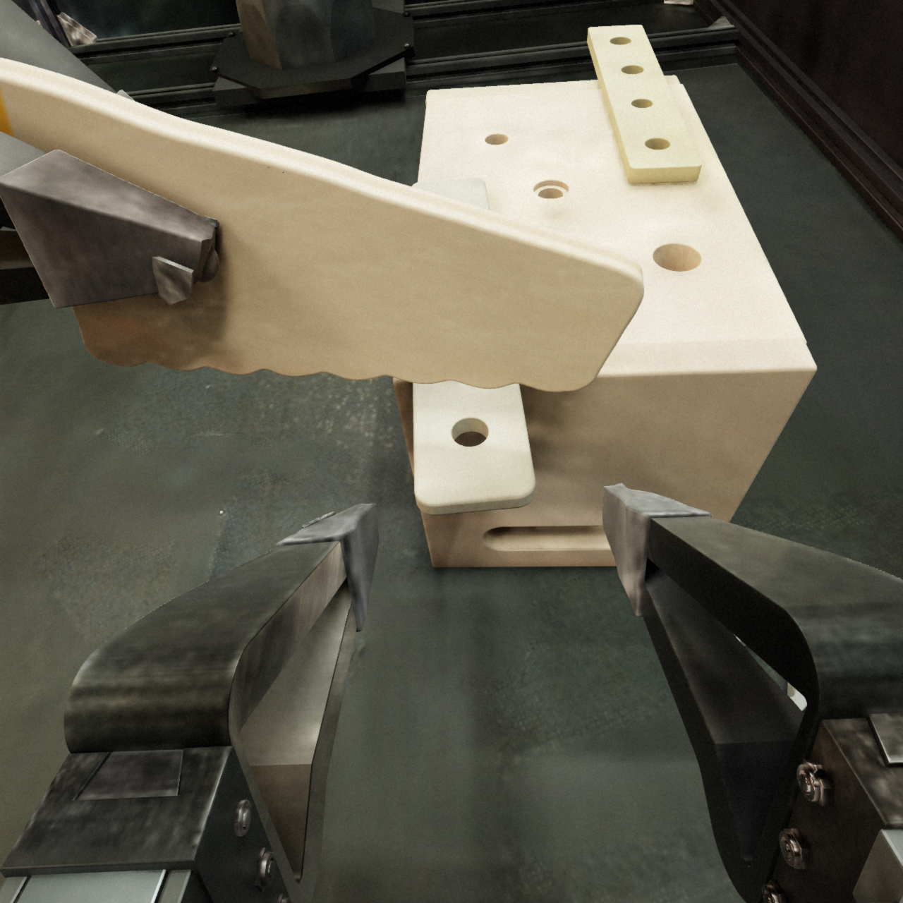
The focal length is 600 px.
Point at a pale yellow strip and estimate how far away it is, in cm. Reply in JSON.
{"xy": [665, 150], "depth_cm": 24.0}
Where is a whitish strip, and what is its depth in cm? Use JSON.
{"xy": [488, 413], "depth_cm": 16.3}
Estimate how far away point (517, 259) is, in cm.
11.7
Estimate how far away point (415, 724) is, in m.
0.243
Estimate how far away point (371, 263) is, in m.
0.122
